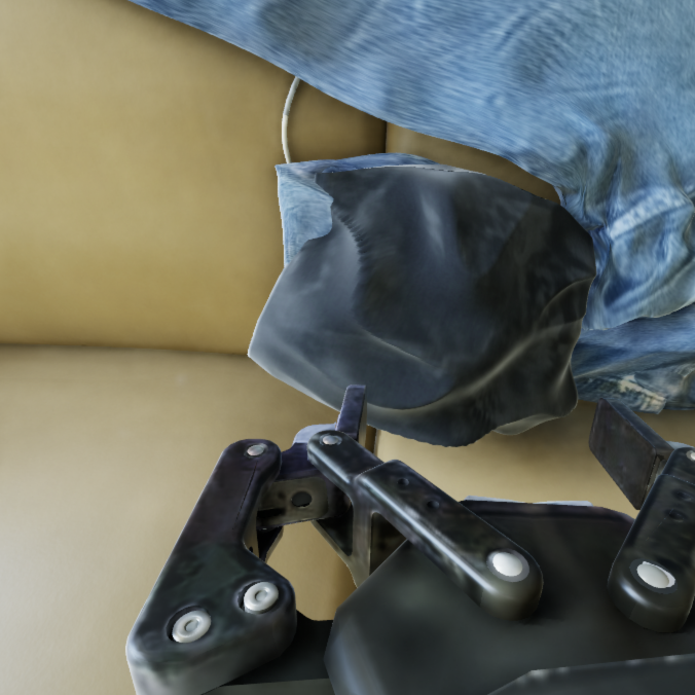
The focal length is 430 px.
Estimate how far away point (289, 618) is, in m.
0.07
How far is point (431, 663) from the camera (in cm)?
6.2
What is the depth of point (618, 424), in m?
0.14
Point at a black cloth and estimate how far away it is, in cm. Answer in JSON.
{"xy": [399, 282], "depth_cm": 23.5}
